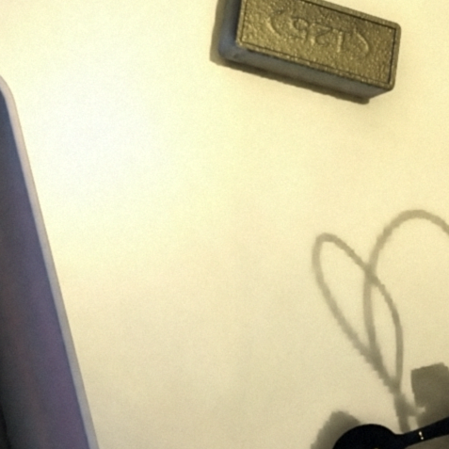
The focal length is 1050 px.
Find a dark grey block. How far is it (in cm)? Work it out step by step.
Position in the image: (255, 24)
Opposite edges: (223, 13), (397, 63)
Apparent size = √((397 − 223)² + (63 − 13)²) = 181 px
Actual size ≈ 12.9 cm
Distance from the camera = focal length × actual size / apparent size = 1050 × 12.9 / 181 = 74.8 cm
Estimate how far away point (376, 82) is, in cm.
73.0
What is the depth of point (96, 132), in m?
0.683
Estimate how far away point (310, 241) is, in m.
0.727
